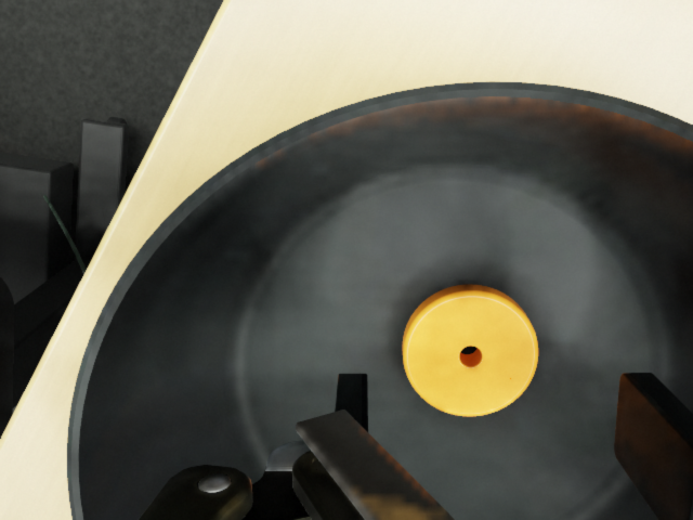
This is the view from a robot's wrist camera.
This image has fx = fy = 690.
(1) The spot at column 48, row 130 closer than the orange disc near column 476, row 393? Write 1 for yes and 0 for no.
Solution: 0
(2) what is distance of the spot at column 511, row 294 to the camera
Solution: 7.8 inches.
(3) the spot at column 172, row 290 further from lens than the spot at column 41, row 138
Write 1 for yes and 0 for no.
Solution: 0
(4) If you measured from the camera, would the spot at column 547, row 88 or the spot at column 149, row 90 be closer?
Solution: The spot at column 547, row 88.
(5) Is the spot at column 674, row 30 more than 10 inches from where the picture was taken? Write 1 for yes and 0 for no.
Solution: 0
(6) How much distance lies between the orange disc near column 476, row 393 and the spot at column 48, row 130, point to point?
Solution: It's about 47.0 inches.
